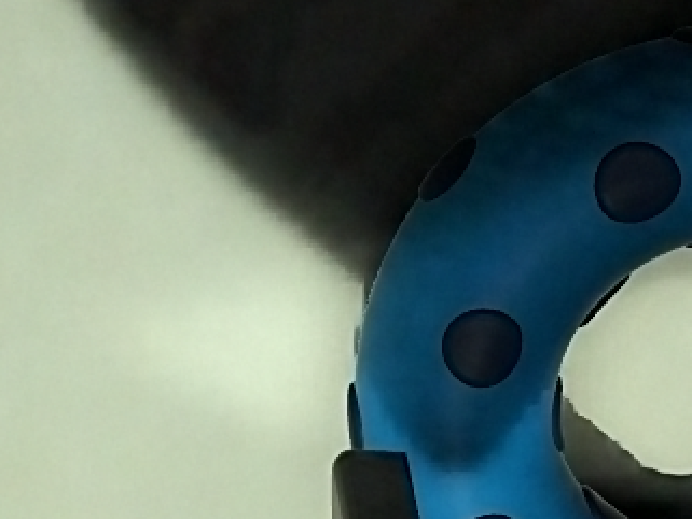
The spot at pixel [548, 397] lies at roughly 22.7cm from the camera.
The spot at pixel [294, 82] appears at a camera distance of 23.4cm.
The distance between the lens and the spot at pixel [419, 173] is 23.9cm.
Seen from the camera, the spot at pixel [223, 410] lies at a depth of 24.7cm.
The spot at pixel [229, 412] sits 24.7cm from the camera.
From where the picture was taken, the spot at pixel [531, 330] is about 21.8cm away.
